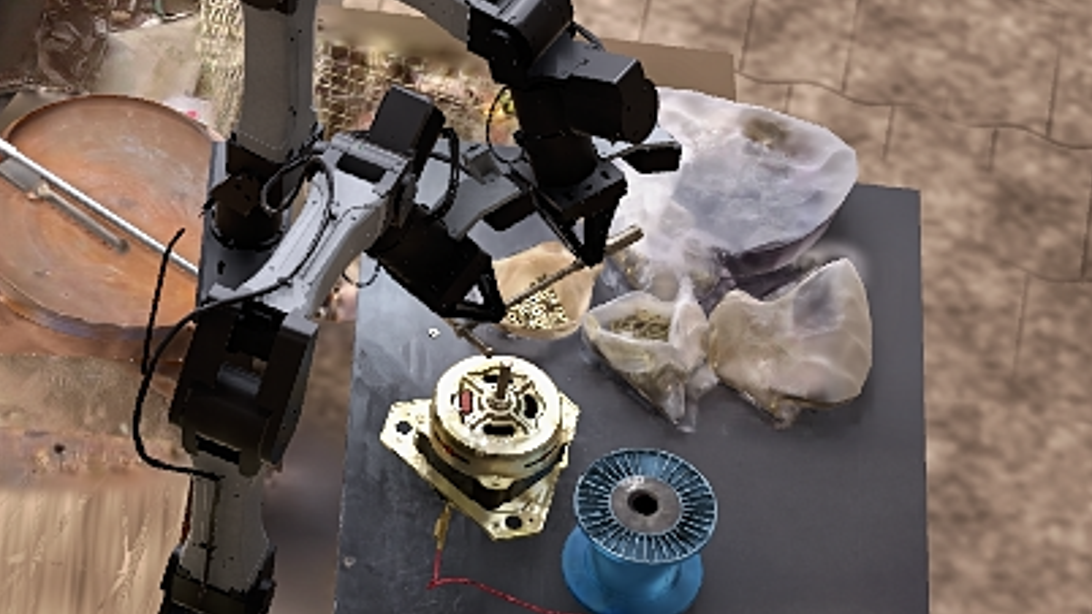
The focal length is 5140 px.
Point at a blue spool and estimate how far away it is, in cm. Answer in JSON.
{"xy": [639, 558], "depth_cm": 441.6}
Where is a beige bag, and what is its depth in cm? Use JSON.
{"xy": [829, 308], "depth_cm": 468.4}
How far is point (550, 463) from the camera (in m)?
4.533
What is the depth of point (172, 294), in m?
5.095
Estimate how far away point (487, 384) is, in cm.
451.9
